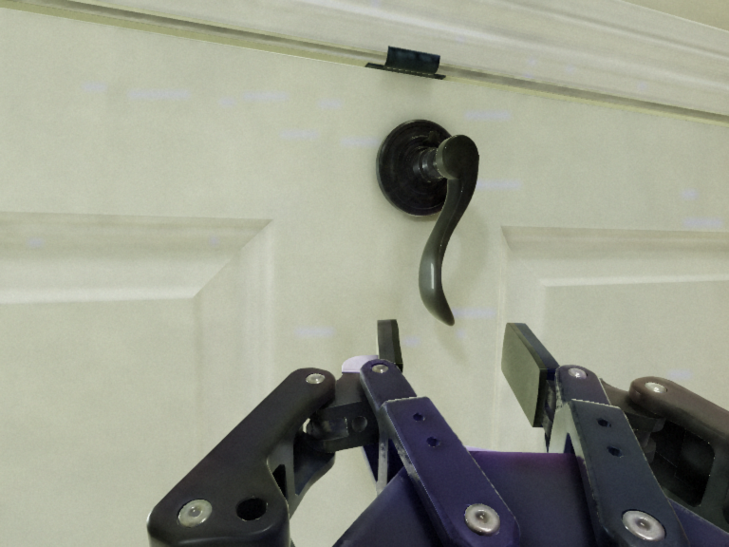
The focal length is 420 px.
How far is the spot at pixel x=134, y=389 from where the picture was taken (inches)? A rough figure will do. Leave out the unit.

10

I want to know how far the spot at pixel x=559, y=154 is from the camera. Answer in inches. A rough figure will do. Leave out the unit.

13

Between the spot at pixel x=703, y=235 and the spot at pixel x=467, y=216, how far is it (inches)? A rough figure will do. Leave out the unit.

11

